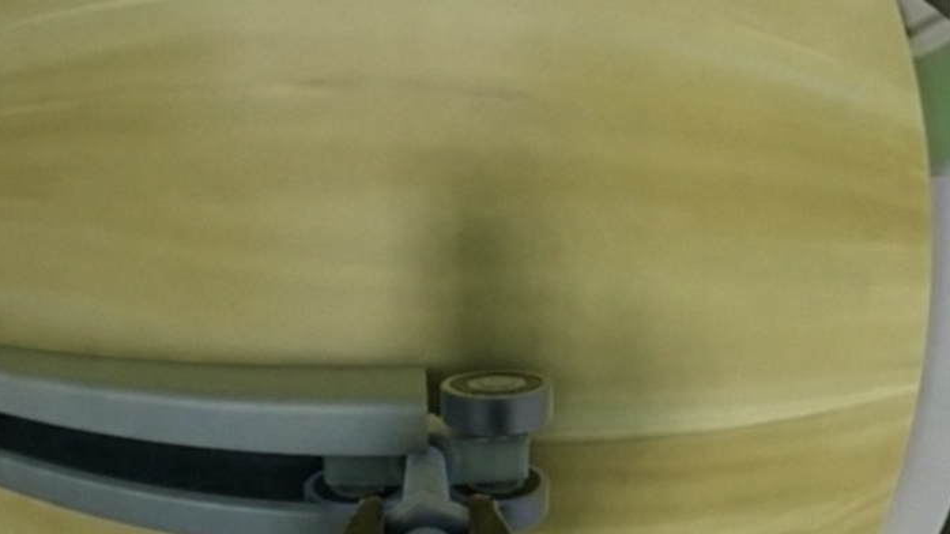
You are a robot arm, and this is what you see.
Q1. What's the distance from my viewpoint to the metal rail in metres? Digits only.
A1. 0.168

